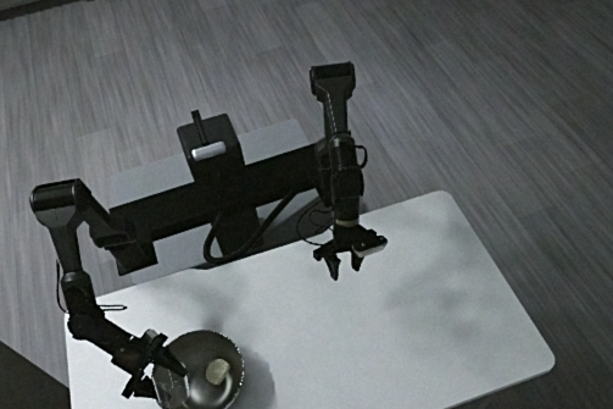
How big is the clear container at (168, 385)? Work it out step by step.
Physical size: about 7.1 cm
Edges: (165, 407), (174, 373)
Size in the image = sqrt((174 - 165)^2 + (407 - 373)^2) = 35 px
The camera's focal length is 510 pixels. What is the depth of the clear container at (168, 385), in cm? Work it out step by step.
Depth = focal length * physical size / size in the image = 510 * 7.1 / 35 = 103.5 cm
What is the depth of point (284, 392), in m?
1.231
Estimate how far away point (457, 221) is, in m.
1.462
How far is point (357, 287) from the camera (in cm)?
137.0
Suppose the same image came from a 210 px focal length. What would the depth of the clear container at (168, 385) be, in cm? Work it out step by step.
Depth = focal length * physical size / size in the image = 210 * 7.1 / 35 = 42.6 cm
